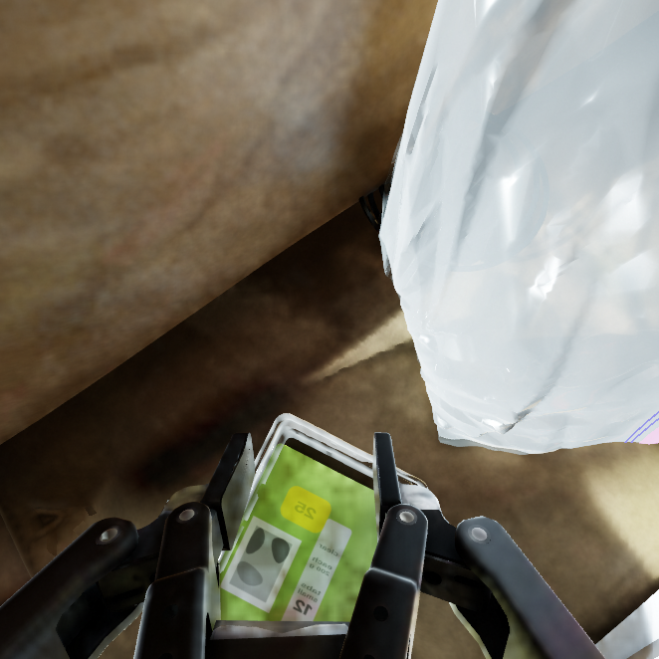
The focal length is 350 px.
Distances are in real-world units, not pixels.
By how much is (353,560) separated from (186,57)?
22.5 cm

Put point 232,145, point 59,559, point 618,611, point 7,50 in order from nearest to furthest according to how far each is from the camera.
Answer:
1. point 7,50
2. point 59,559
3. point 232,145
4. point 618,611

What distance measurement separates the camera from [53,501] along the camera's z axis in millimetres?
237

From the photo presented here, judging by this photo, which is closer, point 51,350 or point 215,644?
point 215,644

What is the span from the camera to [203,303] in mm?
186

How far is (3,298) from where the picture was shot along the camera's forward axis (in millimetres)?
111

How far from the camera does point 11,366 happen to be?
0.458ft

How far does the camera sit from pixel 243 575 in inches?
7.65

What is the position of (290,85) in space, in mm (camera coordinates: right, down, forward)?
(-11, -73, 108)

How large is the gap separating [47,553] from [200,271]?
0.21 meters

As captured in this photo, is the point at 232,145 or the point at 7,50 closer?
the point at 7,50

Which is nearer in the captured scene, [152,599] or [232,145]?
[152,599]

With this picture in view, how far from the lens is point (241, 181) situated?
0.425 ft

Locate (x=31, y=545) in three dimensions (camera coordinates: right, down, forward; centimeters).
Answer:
(-18.3, 13.3, 22.4)

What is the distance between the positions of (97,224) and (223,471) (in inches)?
3.43

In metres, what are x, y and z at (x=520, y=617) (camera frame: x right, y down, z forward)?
(0.041, 0.062, 0.071)

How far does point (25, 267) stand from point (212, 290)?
0.08 metres

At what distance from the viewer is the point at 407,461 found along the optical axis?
200mm

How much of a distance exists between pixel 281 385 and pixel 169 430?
0.07 meters

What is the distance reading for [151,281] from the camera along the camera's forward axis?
0.14 metres

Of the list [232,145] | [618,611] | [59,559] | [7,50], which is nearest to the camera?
[7,50]

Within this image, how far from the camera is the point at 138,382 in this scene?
0.23m

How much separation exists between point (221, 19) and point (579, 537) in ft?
0.84
